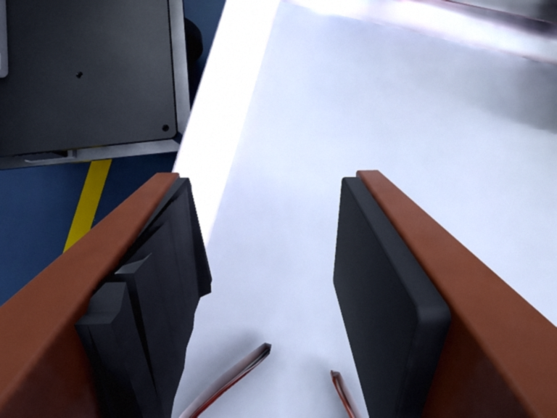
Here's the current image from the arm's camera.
Measure the sideways offset of the headband at [205, 402] from the jaws. In cm, please. 3.4 left
How far does the hand need to go straight ahead to be even with the headband at [205, 402] (cm)? Leave out the unit. 4.5
Tell me whether the jaws would still fall short of the spot at [516, 274] once pushed 20 cm along their axis. Write 1 for yes and 0 for no. 0
Estimate the gripper-frame move that brings the fingertips to the spot at [254, 392]. In cm, please. 1.1 left, 15.1 down and 6.6 forward
The headband at [205, 402] - up or down from the tool axis in the wrist image? down
With depth held fixed, what translation aligns the gripper with the spot at [273, 307] (cm)? 0.0 right and 10.6 down
Which way should you move, and how far in each direction, so you point directly at the spot at [516, 274] (cm)? 14.3 right and 8.4 down
How far should I advance the hand so its fingertips are level with the spot at [273, 307] (cm)? Leave out the unit. 9.1
